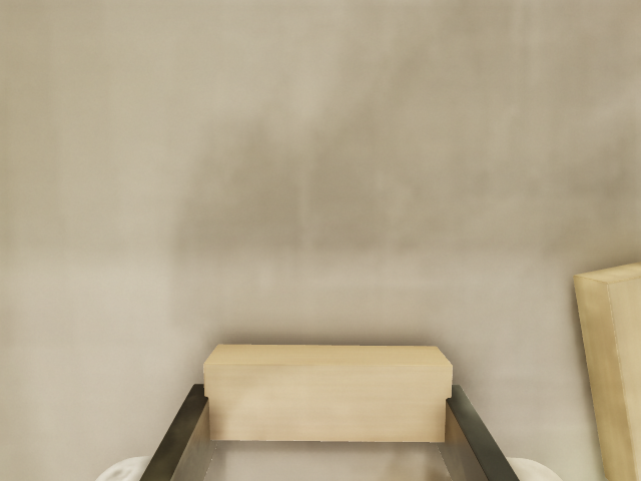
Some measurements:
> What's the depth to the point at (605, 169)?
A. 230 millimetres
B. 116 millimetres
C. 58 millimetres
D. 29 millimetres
B. 116 millimetres
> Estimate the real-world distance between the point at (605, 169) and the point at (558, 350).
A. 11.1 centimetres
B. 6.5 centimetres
B. 6.5 centimetres
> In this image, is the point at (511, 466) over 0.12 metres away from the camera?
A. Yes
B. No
B. No
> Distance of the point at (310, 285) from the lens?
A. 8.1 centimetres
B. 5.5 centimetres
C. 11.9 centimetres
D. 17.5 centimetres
C. 11.9 centimetres
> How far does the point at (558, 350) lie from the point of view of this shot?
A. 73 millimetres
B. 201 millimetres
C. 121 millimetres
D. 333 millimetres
C. 121 millimetres
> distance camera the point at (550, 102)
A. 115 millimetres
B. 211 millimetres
A. 115 millimetres
